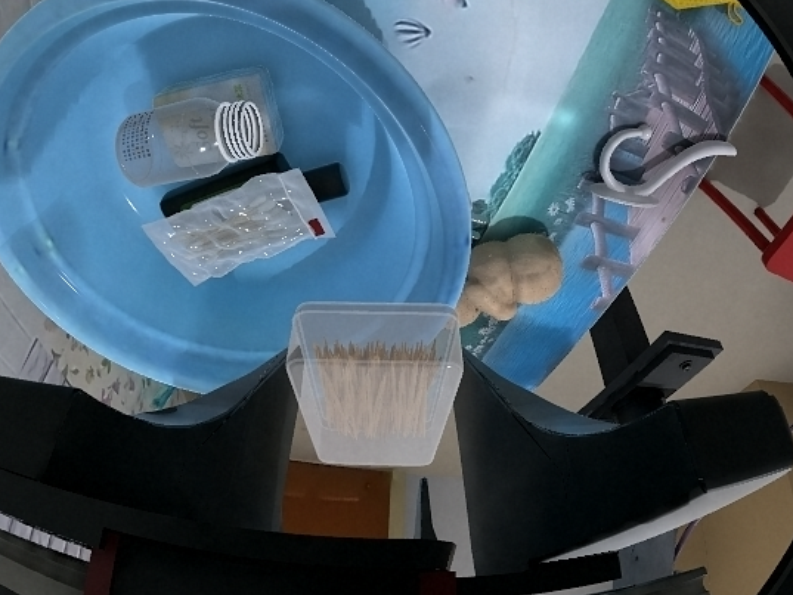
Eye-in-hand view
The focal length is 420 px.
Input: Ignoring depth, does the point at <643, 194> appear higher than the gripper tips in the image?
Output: yes
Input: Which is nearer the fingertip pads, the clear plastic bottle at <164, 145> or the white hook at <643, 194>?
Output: clear plastic bottle
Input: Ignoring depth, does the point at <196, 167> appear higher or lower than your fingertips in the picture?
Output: higher
